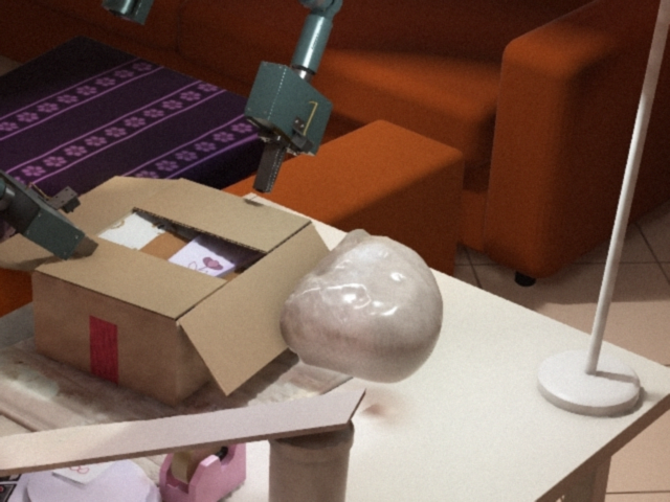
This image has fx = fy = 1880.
What's the distance to the cardboard box seen at (108, 323) from the camera position (centimetres)? Say it as you would aloud.
=> two hundred forty-six centimetres
Depth to the long pale strip seen at (181, 428), please. Report lengths in centimetres. Say it as you would aloud.
=> two hundred seventeen centimetres
Estimate, in the real 3D scene, the distance from the lamp seen at (596, 370) to point (634, 70). Report lengths in centimetres. Say it as you would aloud.
=> one hundred seventy-six centimetres
Which one is less deep in the scene, the lamp seen at (596, 370) or point (25, 456)?
=> point (25, 456)
From where this photo was taken, how far away is point (366, 202) (centimetres)? Say it as you would aloud.
=> three hundred eighty-three centimetres
Quick one: depth of point (553, 358) (centimetres)? Say it as you would aloud.
=> two hundred fifty-nine centimetres
Pick the nearer of point (129, 151) and point (389, 281).
=> point (389, 281)
